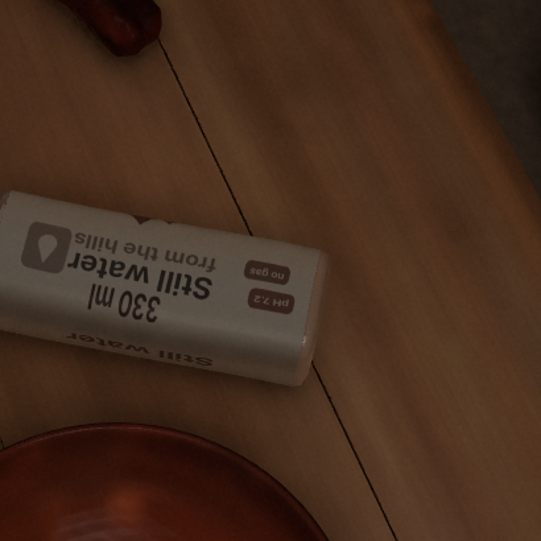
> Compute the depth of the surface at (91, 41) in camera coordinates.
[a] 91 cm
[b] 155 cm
[a] 91 cm
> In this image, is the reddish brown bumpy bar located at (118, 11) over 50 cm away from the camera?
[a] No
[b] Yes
[b] Yes
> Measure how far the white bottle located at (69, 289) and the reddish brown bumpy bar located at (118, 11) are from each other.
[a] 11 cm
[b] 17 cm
[b] 17 cm
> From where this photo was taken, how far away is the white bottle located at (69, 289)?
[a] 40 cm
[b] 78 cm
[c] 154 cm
[b] 78 cm
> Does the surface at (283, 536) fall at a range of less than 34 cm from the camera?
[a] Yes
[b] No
[b] No
